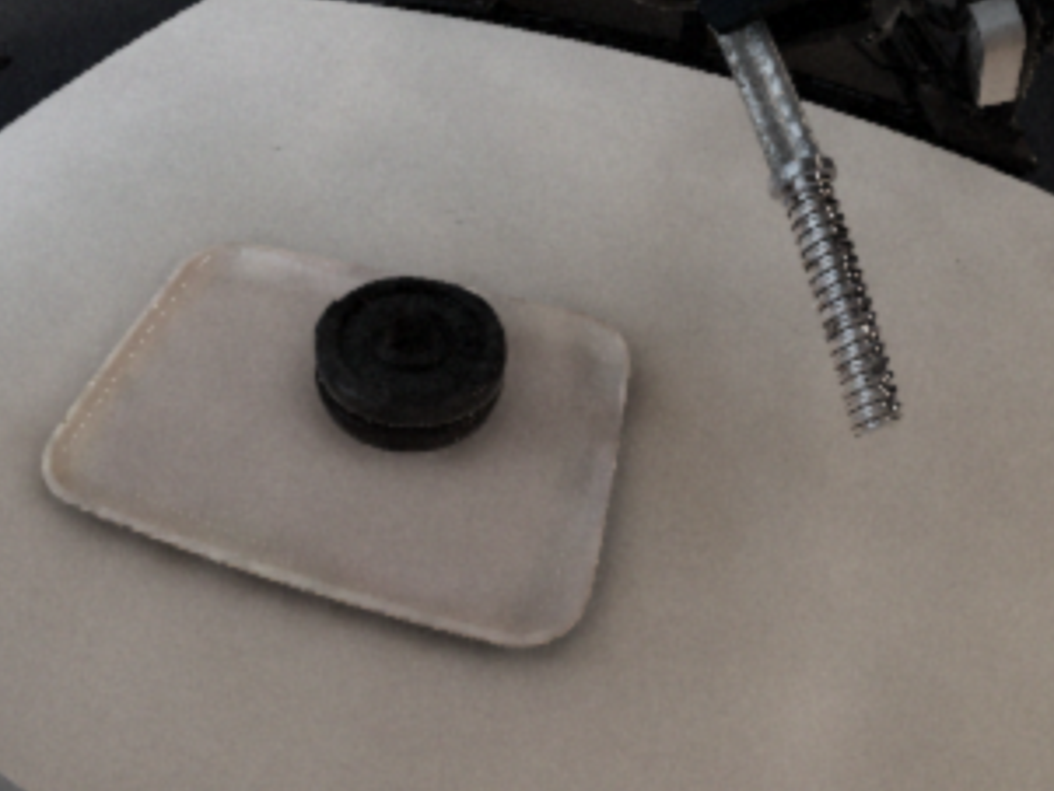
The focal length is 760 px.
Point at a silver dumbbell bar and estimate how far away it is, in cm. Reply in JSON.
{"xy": [786, 124], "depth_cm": 29.3}
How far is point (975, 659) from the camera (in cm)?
27.4
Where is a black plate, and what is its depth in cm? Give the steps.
Position in the image: (414, 383)
Endpoints: (315, 351), (507, 351)
Apparent span = 507 - 315 = 192 px
True span: about 9.0 cm
Distance = focal length * true span / apparent span = 760 * 9.0 / 192 = 35.6 cm
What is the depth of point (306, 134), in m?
0.556
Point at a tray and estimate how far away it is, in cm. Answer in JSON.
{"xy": [246, 484], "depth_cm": 33.5}
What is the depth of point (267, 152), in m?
0.538
